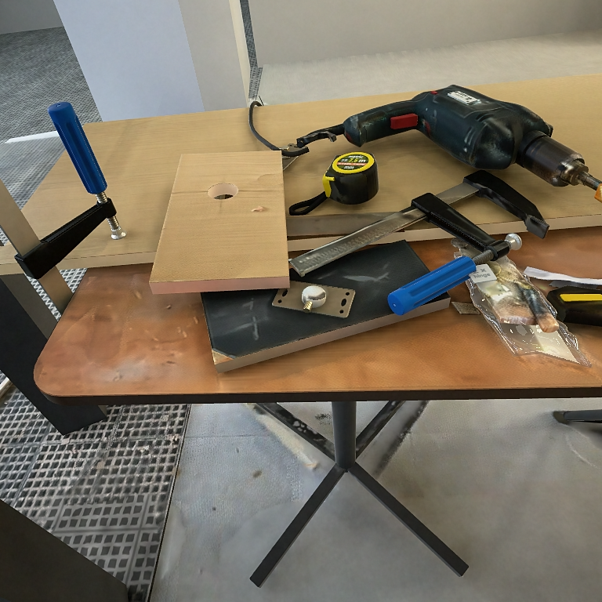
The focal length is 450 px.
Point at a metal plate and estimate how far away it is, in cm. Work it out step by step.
Position in the image: (309, 294)
Edges: (276, 292), (351, 304)
Span in pixels = √((351 - 276)² + (304 - 292)²) = 76 px
Real span ≈ 8.1 cm
Distance from the camera = focal length × real span / span in pixels = 450 × 8.1 / 76 = 48.0 cm
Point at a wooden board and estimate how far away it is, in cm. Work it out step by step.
Position in the image: (255, 227)
Edges: (163, 224), (285, 218)
Span in pixels = √((285 - 163)² + (224 - 218)²) = 122 px
Real span ≈ 14.3 cm
Distance from the camera = focal length × real span / span in pixels = 450 × 14.3 / 122 = 52.7 cm
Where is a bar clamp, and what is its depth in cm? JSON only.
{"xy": [64, 239], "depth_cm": 49.9}
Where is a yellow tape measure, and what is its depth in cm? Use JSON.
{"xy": [345, 177], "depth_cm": 54.2}
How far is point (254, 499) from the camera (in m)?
1.129
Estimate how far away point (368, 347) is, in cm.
44.0
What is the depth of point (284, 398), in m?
0.419
